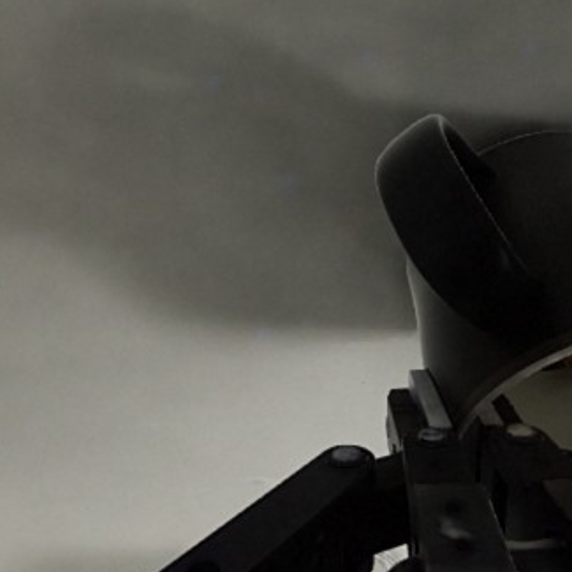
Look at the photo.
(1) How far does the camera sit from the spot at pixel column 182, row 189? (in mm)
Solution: 200 mm
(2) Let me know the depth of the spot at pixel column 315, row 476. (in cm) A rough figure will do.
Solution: 11 cm
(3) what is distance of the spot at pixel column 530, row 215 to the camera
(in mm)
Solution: 148 mm
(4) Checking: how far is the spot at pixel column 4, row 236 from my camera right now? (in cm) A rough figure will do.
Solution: 22 cm
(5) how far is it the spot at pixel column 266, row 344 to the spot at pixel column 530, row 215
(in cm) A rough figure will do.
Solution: 12 cm
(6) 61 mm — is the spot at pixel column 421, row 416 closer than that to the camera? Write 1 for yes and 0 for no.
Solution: 0
